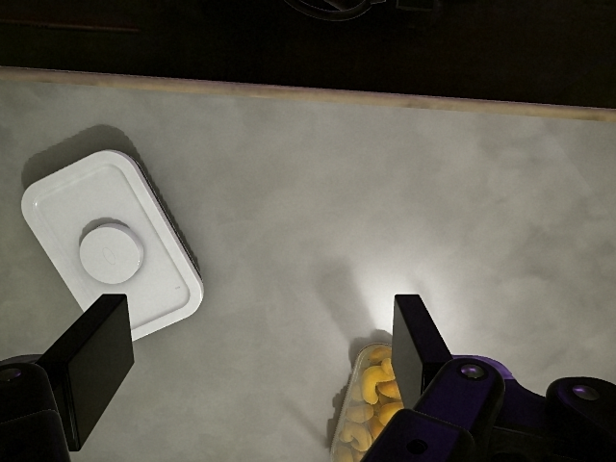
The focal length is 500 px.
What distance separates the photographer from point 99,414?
0.118m

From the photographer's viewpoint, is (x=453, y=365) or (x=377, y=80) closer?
(x=453, y=365)

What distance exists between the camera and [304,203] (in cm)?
45.4

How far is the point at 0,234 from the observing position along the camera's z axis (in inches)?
18.13

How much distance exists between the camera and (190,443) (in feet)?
1.707

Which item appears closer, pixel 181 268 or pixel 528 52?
pixel 181 268

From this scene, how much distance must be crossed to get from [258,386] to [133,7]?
94.6cm

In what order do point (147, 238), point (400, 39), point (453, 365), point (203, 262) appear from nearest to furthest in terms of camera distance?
point (453, 365) → point (147, 238) → point (203, 262) → point (400, 39)

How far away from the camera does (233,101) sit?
1.413 ft

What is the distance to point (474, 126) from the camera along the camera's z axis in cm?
43.7

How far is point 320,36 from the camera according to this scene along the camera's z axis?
112.5 centimetres

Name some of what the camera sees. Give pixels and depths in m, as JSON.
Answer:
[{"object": "white lid", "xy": [79, 216], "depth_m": 0.424}]

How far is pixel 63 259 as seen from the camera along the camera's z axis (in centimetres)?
43.2

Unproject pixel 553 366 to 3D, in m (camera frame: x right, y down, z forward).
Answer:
(0.243, 0.134, 0.499)

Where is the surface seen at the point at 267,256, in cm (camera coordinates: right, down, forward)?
(-3.8, 2.4, 46.7)

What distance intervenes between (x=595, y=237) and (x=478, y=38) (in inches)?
31.62

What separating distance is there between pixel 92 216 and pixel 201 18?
0.830m

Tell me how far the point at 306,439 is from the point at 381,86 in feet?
2.803
